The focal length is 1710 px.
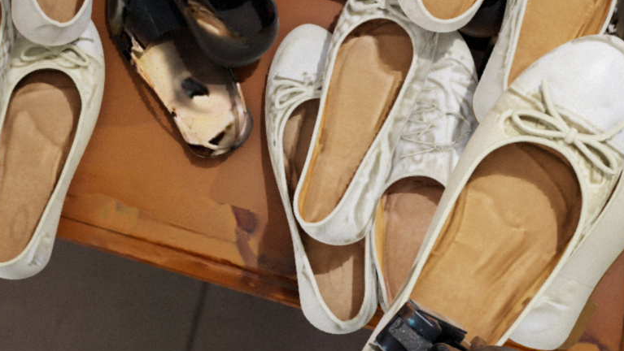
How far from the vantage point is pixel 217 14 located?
1333mm

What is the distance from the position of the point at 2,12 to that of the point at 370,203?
1.098ft

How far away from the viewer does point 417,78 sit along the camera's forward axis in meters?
1.315

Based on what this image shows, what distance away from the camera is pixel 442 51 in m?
1.350

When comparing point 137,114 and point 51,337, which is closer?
point 137,114

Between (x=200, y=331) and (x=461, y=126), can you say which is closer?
(x=461, y=126)

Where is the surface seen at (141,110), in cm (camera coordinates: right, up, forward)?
(-14.0, 5.3, 139.4)

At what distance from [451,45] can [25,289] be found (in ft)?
3.068

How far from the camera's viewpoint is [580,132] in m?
0.941

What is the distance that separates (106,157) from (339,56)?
20.8 centimetres

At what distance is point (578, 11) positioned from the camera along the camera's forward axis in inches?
51.97

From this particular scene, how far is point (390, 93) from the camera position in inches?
52.70

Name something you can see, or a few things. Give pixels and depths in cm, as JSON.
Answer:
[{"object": "white ballet flat", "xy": [325, 202], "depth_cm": 132.1}]

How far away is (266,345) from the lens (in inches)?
83.71

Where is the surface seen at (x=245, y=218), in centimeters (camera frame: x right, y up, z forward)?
(-5.4, -3.5, 138.3)

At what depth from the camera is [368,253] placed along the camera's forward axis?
132.5cm

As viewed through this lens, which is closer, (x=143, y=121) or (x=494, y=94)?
(x=494, y=94)

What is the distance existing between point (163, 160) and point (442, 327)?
0.537 metres
